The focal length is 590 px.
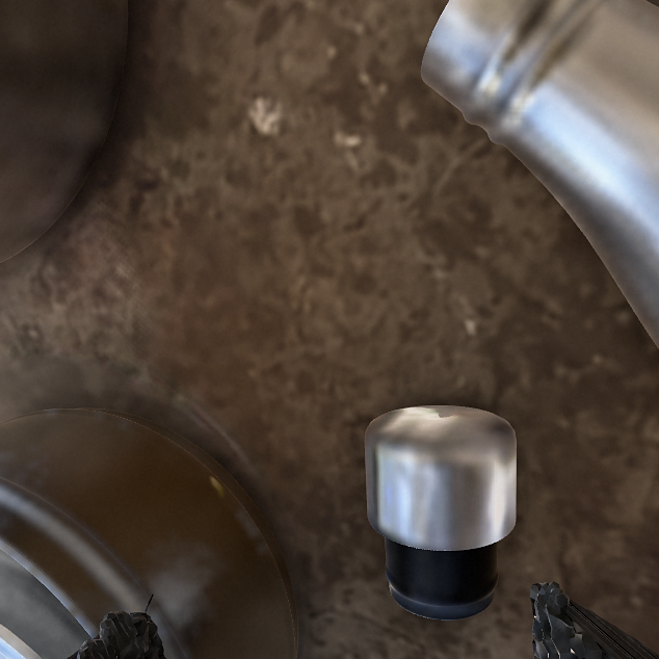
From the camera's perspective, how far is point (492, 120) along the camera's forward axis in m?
0.109

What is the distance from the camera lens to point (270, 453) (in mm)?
178

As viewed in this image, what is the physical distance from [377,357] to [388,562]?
5.4 cm

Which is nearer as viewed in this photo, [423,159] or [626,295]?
[626,295]

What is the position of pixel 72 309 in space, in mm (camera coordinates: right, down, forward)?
(-83, -6, 191)

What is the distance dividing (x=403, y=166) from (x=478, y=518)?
0.293 ft

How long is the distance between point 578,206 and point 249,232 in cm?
9.3

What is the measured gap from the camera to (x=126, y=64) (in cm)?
17.1

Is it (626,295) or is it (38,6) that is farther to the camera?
(38,6)

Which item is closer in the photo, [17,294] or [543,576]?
[543,576]

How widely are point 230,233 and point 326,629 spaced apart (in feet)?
0.411

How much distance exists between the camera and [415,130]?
0.501ft

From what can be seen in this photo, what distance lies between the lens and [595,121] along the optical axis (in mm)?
96

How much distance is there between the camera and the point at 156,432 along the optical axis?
0.571 feet

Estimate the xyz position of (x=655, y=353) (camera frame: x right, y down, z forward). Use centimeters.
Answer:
(8.1, 0.6, 14.4)

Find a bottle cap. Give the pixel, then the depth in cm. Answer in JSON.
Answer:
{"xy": [467, 465], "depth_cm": 12.6}

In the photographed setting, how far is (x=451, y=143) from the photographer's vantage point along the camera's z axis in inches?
5.93

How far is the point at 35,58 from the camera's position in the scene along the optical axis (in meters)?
0.138
